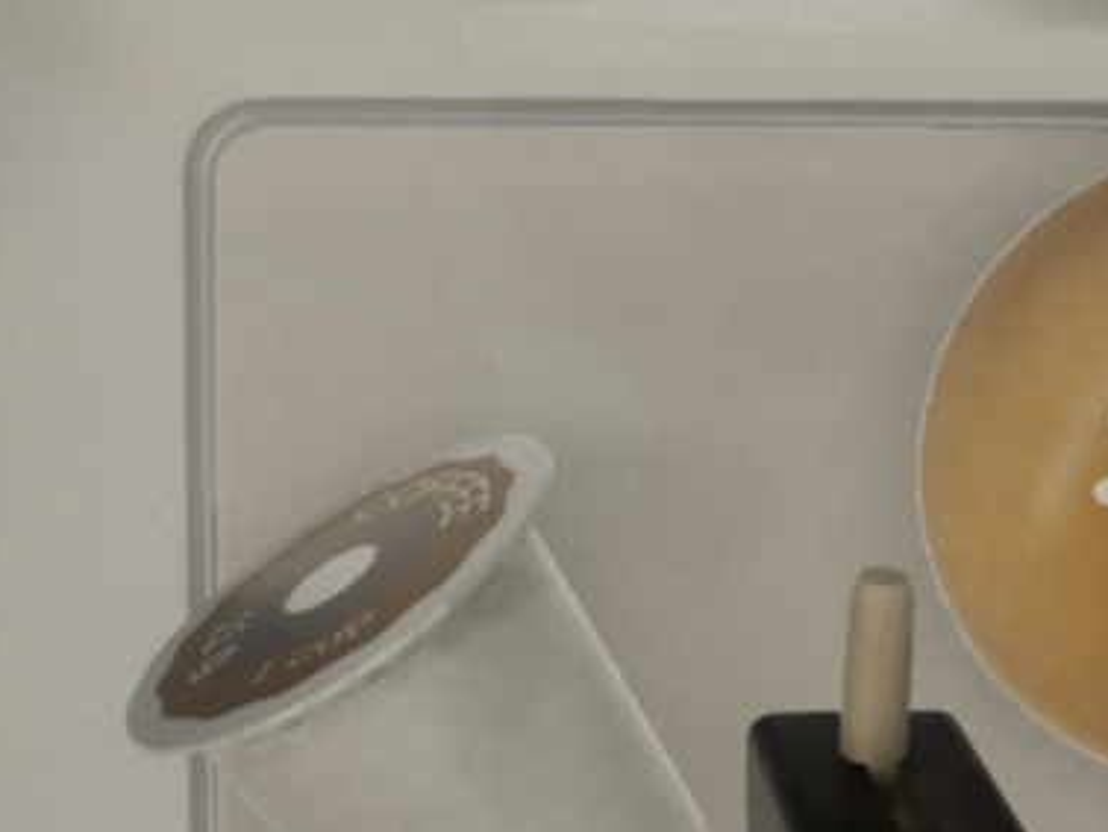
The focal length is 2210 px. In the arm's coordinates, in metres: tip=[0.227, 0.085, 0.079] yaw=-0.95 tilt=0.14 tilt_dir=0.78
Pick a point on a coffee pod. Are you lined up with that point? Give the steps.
Coffee pod: at (368, 765)
Where the gripper would land: (717, 601)
Offset right in the image ≈ -0.038 m
Offset up in the image ≈ -0.006 m
Image right, in the arm's axes = (cos(yaw), sin(yaw)) = (cos(-0.95), sin(-0.95)) = (0.582, -0.813)
Image up, in the arm's axes = (-sin(yaw), cos(yaw)) = (0.813, 0.582)
Move = offset right · image right + offset up · image up = -0.038 · (0.582, -0.813) + (-0.006) · (0.813, 0.582) = (-0.027, 0.027) m
Target = tip + move = (0.227, 0.085) + (-0.027, 0.027) = (0.200, 0.112) m
Length of the move = √((-0.027)² + 0.027²) = 0.038 m
Lined up (within 0.02 m)? 0.038 ≥ 0.02, so no
